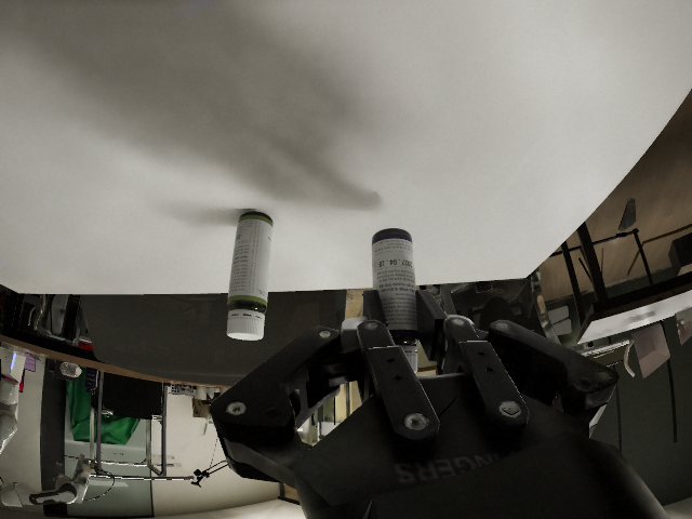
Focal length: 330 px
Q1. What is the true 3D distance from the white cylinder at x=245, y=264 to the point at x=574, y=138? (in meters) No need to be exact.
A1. 0.20 m

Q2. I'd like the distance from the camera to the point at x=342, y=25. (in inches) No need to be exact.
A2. 4 in

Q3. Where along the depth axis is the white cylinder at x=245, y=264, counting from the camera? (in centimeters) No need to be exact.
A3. 18 cm

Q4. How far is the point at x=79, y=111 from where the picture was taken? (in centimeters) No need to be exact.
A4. 11 cm

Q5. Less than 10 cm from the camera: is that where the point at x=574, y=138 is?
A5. no

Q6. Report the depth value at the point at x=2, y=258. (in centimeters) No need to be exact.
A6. 25 cm

